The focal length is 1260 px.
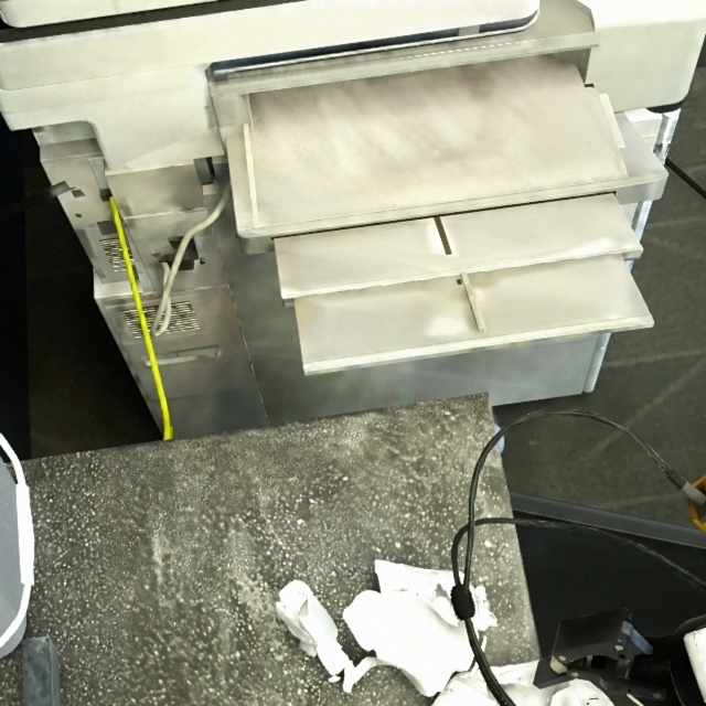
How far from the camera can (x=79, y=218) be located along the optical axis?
1.380 metres

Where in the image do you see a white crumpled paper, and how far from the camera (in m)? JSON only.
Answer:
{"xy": [415, 626], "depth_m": 0.950}

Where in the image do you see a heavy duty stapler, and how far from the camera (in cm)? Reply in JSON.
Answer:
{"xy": [40, 671], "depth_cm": 93.7}

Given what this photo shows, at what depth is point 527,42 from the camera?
1185 mm

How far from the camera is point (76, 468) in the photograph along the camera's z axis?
107.3 centimetres

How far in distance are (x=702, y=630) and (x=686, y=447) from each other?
125.9 cm

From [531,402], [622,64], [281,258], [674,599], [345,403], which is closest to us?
[281,258]

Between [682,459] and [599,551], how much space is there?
0.729 m

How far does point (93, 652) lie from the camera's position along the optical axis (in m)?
1.004

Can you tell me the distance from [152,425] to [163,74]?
0.969m

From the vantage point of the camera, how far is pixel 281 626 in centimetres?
100.7

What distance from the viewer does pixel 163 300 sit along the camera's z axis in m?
1.349

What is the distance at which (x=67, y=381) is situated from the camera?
2.079 m

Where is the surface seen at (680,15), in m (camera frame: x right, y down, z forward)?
(0.307, -0.317, 1.184)

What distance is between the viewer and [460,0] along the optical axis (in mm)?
1117

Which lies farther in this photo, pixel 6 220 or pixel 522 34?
pixel 6 220

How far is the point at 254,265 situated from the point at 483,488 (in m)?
0.537

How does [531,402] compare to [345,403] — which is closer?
[345,403]

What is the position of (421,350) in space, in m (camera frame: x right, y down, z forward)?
(0.056, -0.002, 1.031)
